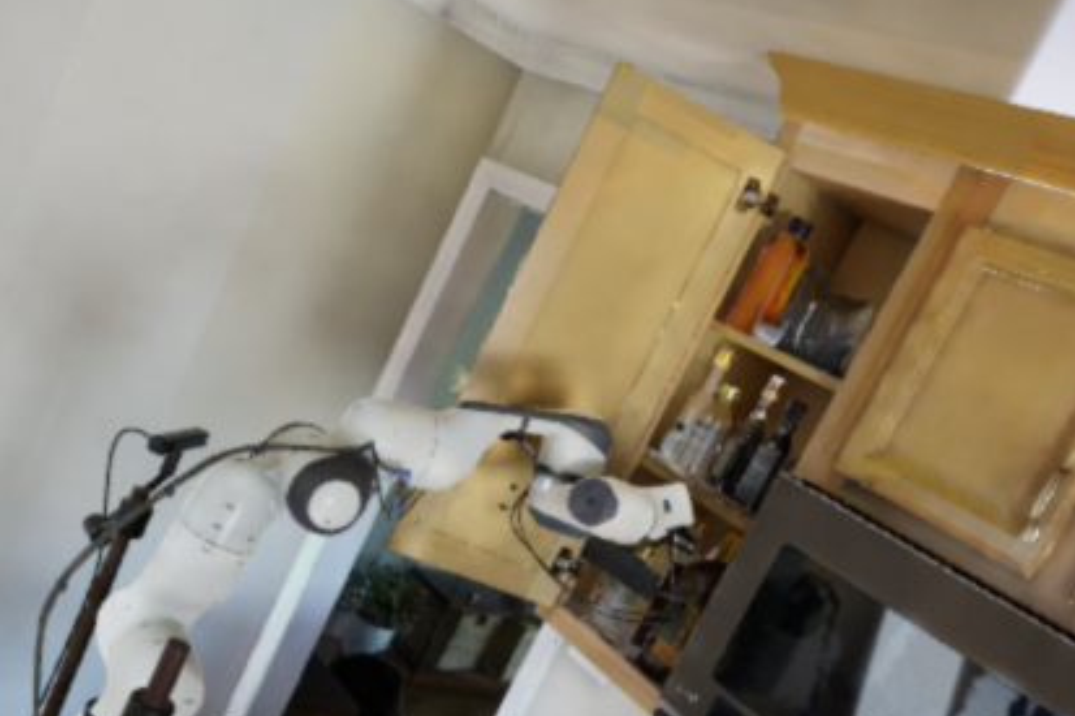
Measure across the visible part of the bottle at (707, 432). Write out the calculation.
Actual span ≈ 15.9 cm
Endpoints: (688, 471), (731, 385)
Span in pixels = √((731 − 688)² + (471 − 385)²) = 96 px
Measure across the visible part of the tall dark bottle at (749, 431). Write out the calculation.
Actual span ≈ 20.5 cm
Endpoints: (718, 489), (779, 377)
Span in pixels = √((779 − 718)² + (489 − 377)²) = 128 px
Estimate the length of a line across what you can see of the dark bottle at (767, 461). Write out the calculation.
Actual span ≈ 18.7 cm
Endpoints: (744, 505), (801, 401)
Span in pixels = √((801 − 744)² + (505 − 401)²) = 119 px
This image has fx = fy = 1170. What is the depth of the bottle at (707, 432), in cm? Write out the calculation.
Depth = focal length × actual span / span in pixels = 1170 × 15.9 / 96 = 193.8 cm
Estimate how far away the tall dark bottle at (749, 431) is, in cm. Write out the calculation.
Depth = focal length × actual span / span in pixels = 1170 × 20.5 / 128 = 187.4 cm
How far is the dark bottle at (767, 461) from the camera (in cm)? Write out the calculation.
Depth = focal length × actual span / span in pixels = 1170 × 18.7 / 119 = 183.9 cm
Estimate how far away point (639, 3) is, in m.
2.034
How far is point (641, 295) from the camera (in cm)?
192.8
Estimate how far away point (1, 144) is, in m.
2.414
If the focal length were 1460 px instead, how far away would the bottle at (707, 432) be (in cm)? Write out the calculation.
Depth = focal length × actual span / span in pixels = 1460 × 15.9 / 96 = 241.8 cm
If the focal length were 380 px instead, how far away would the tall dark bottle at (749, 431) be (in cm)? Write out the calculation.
Depth = focal length × actual span / span in pixels = 380 × 20.5 / 128 = 60.9 cm
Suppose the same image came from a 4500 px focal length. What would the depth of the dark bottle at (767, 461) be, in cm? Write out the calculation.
Depth = focal length × actual span / span in pixels = 4500 × 18.7 / 119 = 707.1 cm
